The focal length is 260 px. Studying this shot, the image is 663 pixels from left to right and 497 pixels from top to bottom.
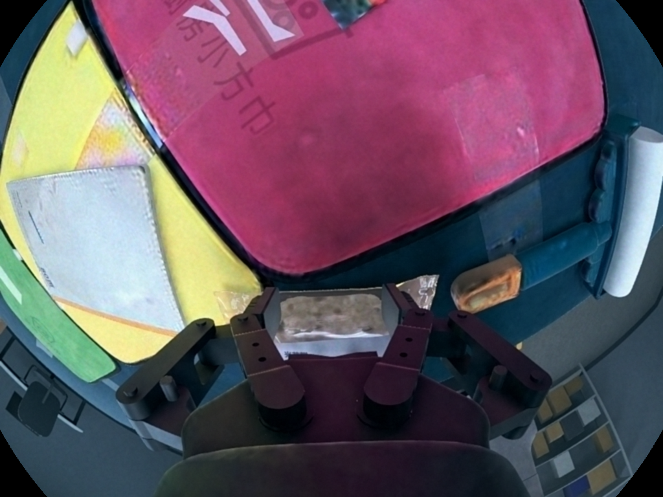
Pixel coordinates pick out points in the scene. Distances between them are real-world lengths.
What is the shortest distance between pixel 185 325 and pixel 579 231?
32.2 centimetres

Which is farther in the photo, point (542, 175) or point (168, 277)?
point (168, 277)

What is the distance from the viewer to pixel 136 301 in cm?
17.1

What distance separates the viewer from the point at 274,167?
127 millimetres

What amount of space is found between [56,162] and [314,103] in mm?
200

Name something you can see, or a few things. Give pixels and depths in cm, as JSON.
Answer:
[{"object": "pink towel", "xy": [430, 78], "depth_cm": 10.2}, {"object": "green towel", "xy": [75, 350], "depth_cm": 25.0}, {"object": "white notebook", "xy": [72, 242], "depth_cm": 13.9}]

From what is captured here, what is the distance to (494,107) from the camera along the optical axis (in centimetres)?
10.7

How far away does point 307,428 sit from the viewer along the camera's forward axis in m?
0.053

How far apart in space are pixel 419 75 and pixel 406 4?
3.9 centimetres

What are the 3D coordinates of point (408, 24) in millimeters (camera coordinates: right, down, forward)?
(37, -106, 87)

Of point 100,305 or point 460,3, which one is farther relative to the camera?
point 100,305

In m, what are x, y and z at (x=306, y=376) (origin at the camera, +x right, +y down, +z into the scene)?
(-0.008, 0.039, 0.073)

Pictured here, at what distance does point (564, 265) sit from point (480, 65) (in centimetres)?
14.6

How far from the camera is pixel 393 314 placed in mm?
124

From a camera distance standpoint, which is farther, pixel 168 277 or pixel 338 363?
pixel 168 277

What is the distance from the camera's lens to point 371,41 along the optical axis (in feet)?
0.306

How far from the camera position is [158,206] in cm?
13.5

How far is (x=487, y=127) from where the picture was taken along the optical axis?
0.113m
